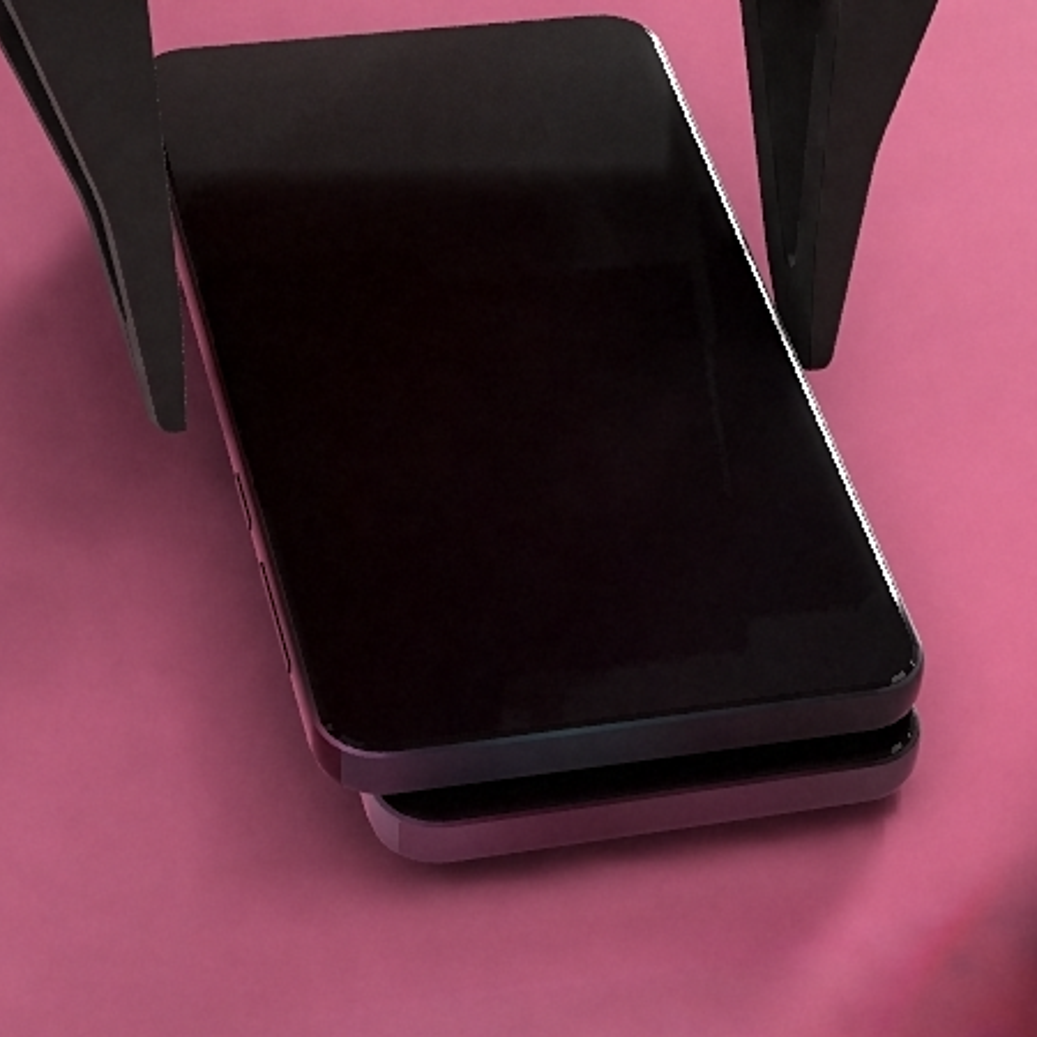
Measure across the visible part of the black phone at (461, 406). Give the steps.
Actual size ≈ 8.3 cm
Edge pixels: (233, 468), (781, 320)
Apparent size = √((781 − 233)² + (468 − 320)²) = 568 px
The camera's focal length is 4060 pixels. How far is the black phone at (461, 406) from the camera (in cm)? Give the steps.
Distance = focal length × actual size / apparent size = 4060 × 8.3 / 568 = 59.3 cm
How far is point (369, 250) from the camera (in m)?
0.58
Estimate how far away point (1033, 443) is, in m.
0.59
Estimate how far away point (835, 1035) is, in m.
0.50
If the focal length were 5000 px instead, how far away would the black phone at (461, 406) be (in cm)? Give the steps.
Distance = focal length × actual size / apparent size = 5000 × 8.3 / 568 = 73.1 cm
